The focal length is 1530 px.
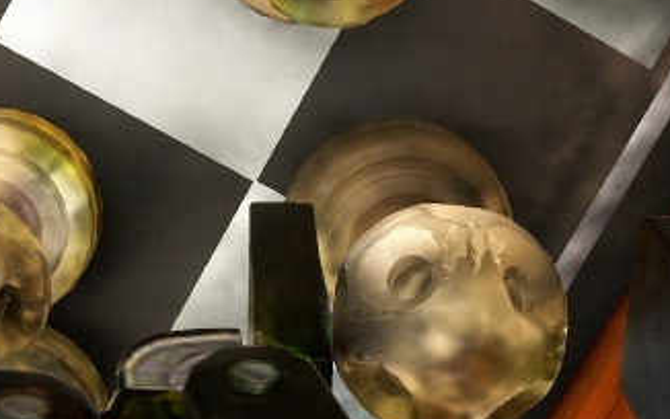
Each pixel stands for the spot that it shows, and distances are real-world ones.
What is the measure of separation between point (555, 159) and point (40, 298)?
0.080m

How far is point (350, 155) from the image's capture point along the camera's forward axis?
19.8cm

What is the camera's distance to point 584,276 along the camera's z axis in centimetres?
21.4

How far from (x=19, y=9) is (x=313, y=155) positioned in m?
0.043

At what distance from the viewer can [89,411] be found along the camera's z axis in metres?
0.117

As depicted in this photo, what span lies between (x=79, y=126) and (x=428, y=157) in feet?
0.154

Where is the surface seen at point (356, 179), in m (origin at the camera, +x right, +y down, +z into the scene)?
(0.003, -0.004, 0.196)

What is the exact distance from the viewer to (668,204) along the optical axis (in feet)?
0.697

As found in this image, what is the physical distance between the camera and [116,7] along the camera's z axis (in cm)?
20.0

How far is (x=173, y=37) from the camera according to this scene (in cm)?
20.2

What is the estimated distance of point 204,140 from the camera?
20.5 cm

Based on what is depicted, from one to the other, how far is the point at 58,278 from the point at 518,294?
0.064 meters

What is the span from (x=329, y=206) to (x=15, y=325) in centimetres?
5.1

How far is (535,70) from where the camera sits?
0.207 metres

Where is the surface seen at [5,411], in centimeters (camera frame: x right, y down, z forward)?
(-2.5, 1.5, 11.4)

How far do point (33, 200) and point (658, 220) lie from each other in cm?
7.8

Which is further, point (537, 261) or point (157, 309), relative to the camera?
point (157, 309)

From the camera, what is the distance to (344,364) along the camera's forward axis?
0.160 meters

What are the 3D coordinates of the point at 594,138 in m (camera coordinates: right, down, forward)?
(0.035, -0.010, 0.210)
